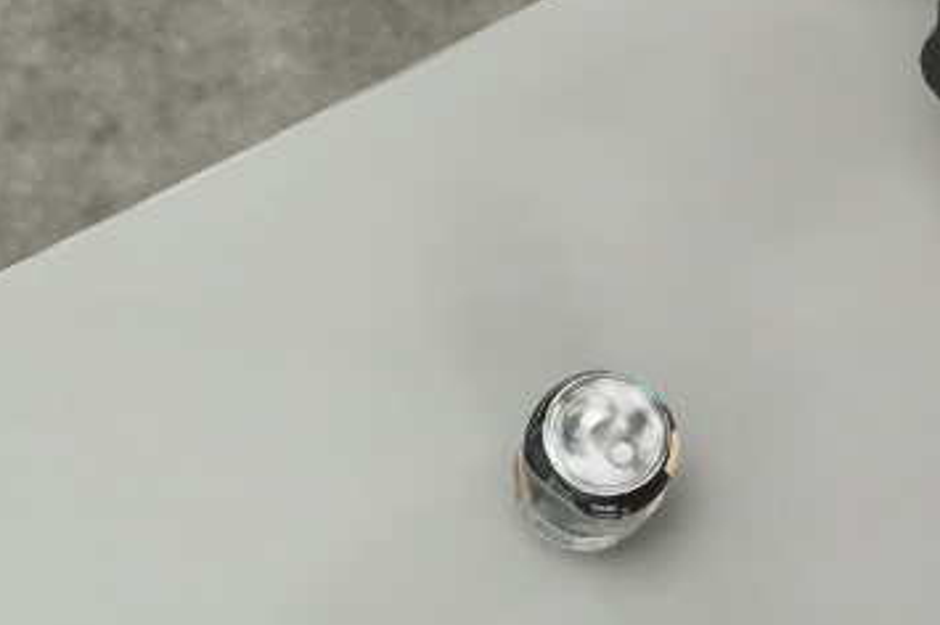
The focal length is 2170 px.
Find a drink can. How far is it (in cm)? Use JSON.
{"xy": [583, 499], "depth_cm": 95.2}
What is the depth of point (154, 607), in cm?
106.6
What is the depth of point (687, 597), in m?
1.04
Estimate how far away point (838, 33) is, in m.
1.09
